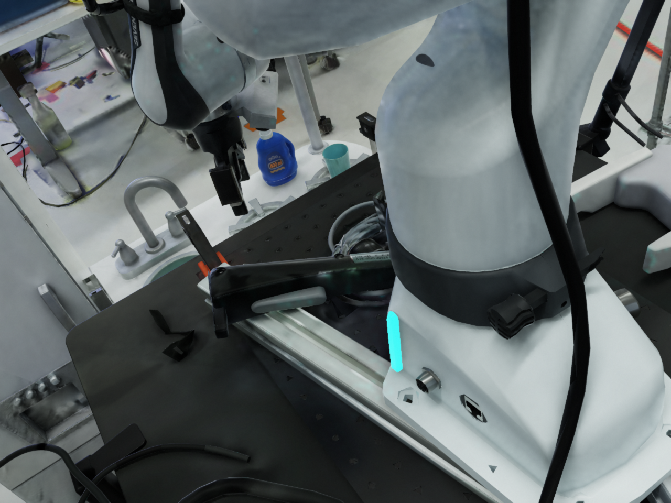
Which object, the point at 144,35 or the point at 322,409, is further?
the point at 144,35

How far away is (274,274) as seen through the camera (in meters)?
0.522

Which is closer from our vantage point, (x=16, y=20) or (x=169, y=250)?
(x=169, y=250)

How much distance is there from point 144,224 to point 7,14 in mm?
1207

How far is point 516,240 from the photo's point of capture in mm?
331

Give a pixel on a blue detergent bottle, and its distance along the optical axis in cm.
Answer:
[270, 150], 114.1 cm

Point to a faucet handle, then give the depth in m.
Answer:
(127,255), 1.086 m

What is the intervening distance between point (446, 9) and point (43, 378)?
2.657 ft

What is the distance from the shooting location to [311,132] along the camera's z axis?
1220 mm

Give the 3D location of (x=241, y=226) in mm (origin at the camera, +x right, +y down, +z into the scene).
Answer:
(-171, -46, 1095)

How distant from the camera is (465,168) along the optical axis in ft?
0.974

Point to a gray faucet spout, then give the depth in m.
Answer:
[181, 199], 1.052 m

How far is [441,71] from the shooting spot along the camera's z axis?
309 mm

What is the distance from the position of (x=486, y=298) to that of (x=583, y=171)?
396 millimetres

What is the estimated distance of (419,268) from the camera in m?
0.362

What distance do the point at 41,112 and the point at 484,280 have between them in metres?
2.405

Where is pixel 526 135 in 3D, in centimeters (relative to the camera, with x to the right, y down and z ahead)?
(8.4, -5.1, 26.4)

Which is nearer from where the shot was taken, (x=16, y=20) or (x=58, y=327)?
(x=58, y=327)

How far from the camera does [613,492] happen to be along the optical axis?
37.2 centimetres

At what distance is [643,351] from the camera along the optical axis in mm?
369
